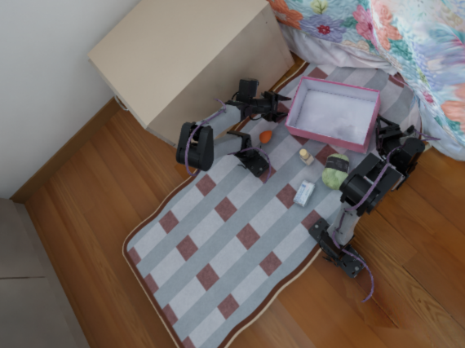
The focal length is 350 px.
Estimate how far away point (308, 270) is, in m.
1.183
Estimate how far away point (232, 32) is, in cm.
114.3
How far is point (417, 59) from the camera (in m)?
0.903
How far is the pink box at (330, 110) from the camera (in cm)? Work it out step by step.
Real size: about 30.3 cm
Endpoints: (292, 100), (375, 123)
Size in the image = sqrt((375 - 292)^2 + (123 - 100)^2) = 86 px
Distance = focal length * real size / size in the image = 350 * 30.3 / 86 = 123.3 cm
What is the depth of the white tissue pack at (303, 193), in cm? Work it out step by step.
Real size: about 8.7 cm
Endpoints: (298, 204), (309, 182)
Size in the image = sqrt((309 - 298)^2 + (204 - 182)^2) = 25 px
Distance = focal length * real size / size in the image = 350 * 8.7 / 25 = 121.8 cm
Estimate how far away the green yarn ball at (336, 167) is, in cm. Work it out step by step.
Real size: about 12.3 cm
Endpoints: (330, 188), (341, 154)
Size in the image = sqrt((341 - 330)^2 + (188 - 154)^2) = 36 px
Distance = focal length * real size / size in the image = 350 * 12.3 / 36 = 119.6 cm
